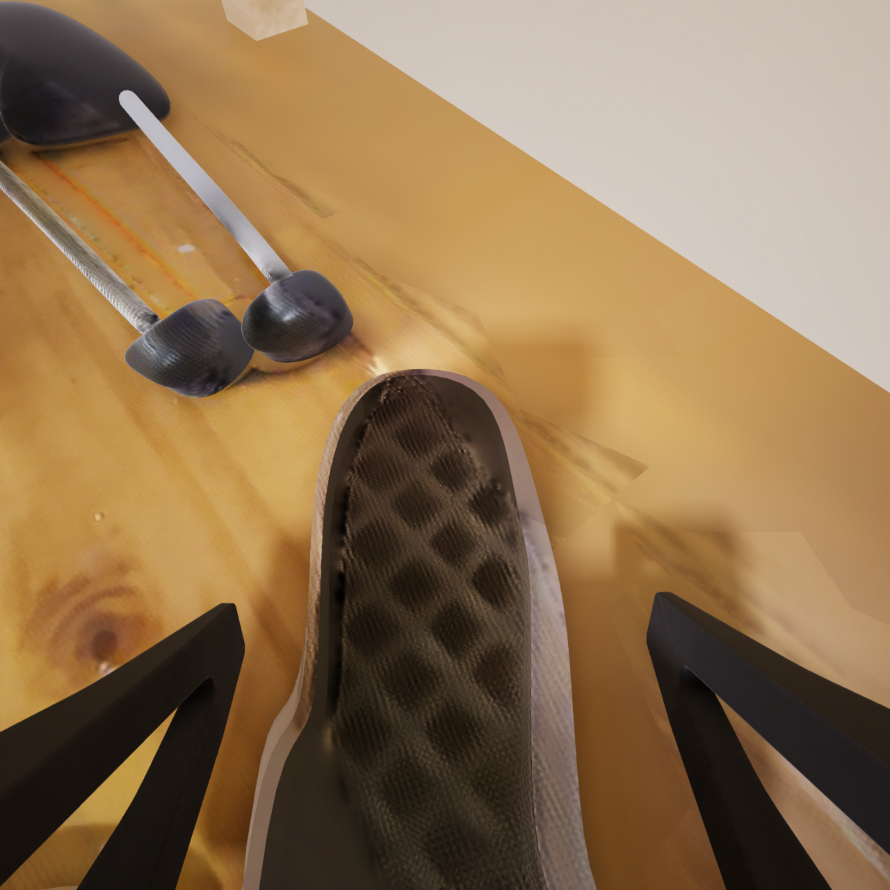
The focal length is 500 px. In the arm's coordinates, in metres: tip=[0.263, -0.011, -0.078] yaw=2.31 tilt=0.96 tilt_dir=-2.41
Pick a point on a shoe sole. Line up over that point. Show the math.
Shoe sole: at (458, 608)
Going straight down, the gripper lands at: (442, 637)
Gap right in the picture ≈ 0.004 m
Gap up in the picture ≈ 0.007 m
Picture right, in the arm's axes = (cos(yaw), sin(yaw)) = (cos(2.31), sin(2.31)) = (-0.674, 0.739)
Picture up, in the arm's axes = (-sin(yaw), cos(yaw)) = (-0.739, -0.674)
Move = gap right × picture right + gap up × picture up = 0.004 × (-0.674, 0.739) + 0.007 × (-0.739, -0.674) = (-0.008, -0.002) m
Target = tip + move = (0.263, -0.011) + (-0.008, -0.002) = (0.255, -0.013) m
Length of the move = √((-0.008)² + (-0.002)²) = 0.008 m
Lined up already (within 0.02 m)? 0.008 < 0.02, so yes
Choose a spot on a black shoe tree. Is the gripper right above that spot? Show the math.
Black shoe tree: at (109, 92)
Going straight down, the gripper lands at: (442, 637)
Gap right in the picture ≈ -0.175 m
Gap up in the picture ≈ 0.276 m
Picture right, in the arm's axes = (cos(yaw), sin(yaw)) = (cos(2.31), sin(2.31)) = (-0.674, 0.739)
Picture up, in the arm's axes = (-sin(yaw), cos(yaw)) = (-0.739, -0.674)
Move = gap right × picture right + gap up × picture up = -0.175 × (-0.674, 0.739) + 0.276 × (-0.739, -0.674) = (-0.086, -0.315) m
Target = tip + move = (0.263, -0.011) + (-0.086, -0.315) = (0.177, -0.326) m
Length of the move = √((-0.086)² + (-0.315)²) = 0.327 m
Lined up (within 0.02 m)? 0.327 ≥ 0.02, so no
